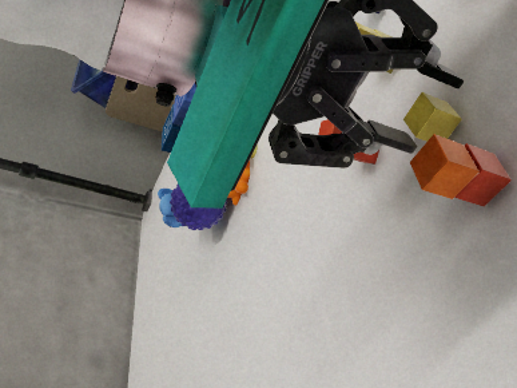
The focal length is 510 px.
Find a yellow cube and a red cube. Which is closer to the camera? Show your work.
Yellow cube: pixel (429, 113), depth ≈ 36.5 cm
Red cube: pixel (492, 170), depth ≈ 31.4 cm
Comparison: 31.4 < 36.5
Closer: red cube
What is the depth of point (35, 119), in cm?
163.4
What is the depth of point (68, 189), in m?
1.35
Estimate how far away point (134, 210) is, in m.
1.41
